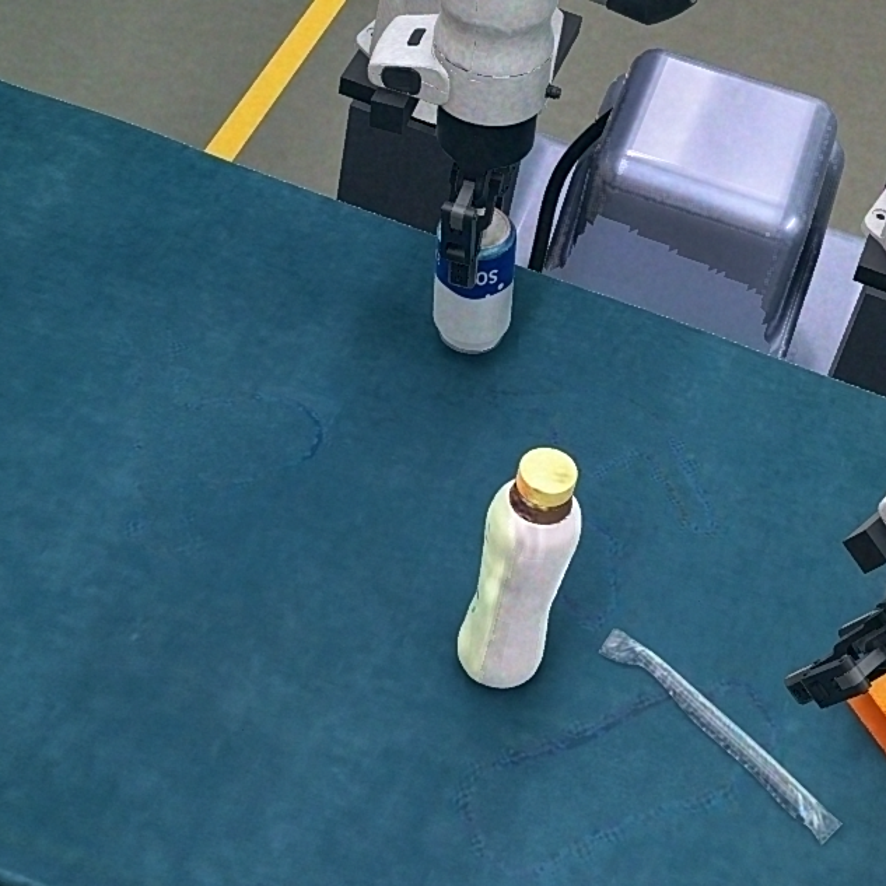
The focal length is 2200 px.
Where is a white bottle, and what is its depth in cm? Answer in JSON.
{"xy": [518, 592], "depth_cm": 152.7}
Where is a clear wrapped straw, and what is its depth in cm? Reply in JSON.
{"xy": [771, 778], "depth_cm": 160.5}
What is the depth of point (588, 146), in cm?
208.1
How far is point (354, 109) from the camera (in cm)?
201.2
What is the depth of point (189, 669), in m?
1.579
